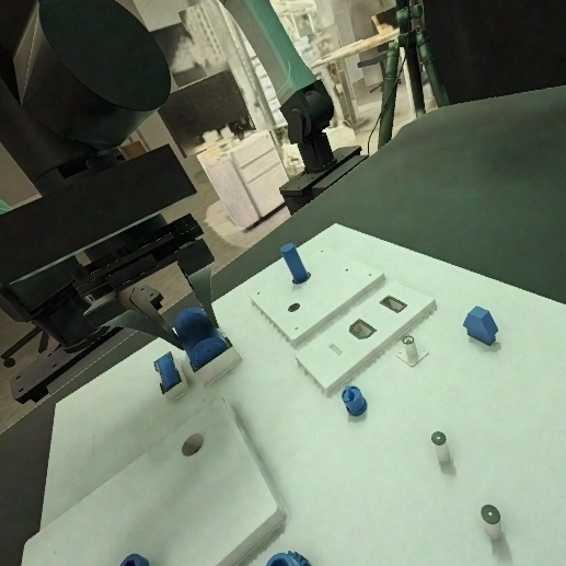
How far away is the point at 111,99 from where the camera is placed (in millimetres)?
172

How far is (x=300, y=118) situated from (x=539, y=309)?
50.9 centimetres

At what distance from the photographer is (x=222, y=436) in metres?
0.244

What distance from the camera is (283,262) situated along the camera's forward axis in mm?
440

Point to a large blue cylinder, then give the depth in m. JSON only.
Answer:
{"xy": [203, 348], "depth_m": 0.303}

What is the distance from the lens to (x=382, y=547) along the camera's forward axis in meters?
0.162

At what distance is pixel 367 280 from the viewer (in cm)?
32.2

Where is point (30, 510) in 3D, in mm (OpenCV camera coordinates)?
(-197, 182, 297)

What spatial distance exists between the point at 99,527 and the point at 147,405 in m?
0.106

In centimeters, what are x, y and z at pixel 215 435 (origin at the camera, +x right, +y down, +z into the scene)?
(-4.5, 10.8, 24.8)

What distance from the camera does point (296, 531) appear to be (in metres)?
0.186

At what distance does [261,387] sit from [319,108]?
1.687ft

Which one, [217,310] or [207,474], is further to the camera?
[217,310]

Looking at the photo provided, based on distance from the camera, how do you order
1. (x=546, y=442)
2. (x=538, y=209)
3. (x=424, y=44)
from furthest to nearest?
1. (x=424, y=44)
2. (x=538, y=209)
3. (x=546, y=442)

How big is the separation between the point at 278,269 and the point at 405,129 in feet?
1.604

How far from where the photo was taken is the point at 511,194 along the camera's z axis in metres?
0.364

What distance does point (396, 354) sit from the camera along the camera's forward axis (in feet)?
0.812

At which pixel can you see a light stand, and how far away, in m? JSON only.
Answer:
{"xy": [402, 16], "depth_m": 0.735}

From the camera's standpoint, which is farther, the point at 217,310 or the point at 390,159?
the point at 390,159
